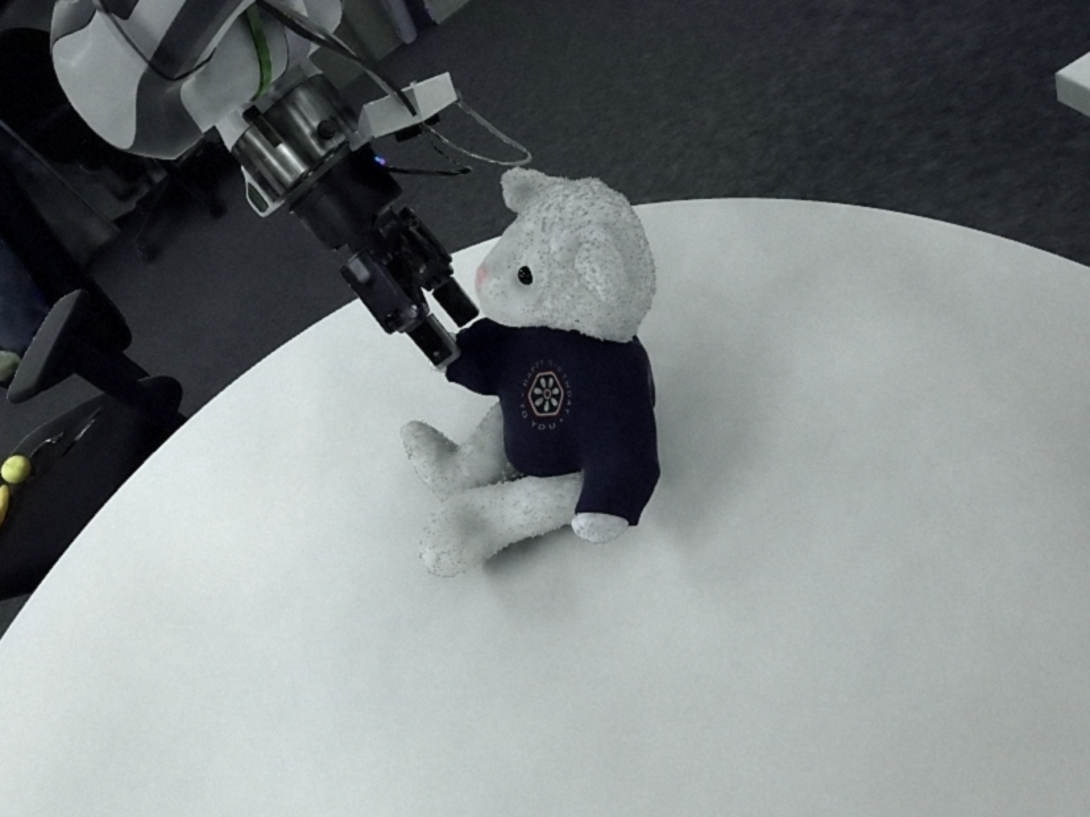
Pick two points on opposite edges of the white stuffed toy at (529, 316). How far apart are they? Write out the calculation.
Physical span ~ 26.1 cm
Edges: (528, 168), (531, 536)
Span in the image = sqrt((531 - 528)**2 + (536 - 168)**2) = 368 px
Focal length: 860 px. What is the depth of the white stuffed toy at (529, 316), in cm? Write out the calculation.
Distance from the camera = focal length * physical span / span in the image = 860 * 26.1 / 368 = 61.0 cm
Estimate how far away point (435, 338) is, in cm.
61.3
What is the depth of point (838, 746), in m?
0.456
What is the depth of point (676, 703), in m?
0.517
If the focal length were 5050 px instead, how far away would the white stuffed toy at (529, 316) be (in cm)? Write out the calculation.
Distance from the camera = focal length * physical span / span in the image = 5050 * 26.1 / 368 = 358.2 cm
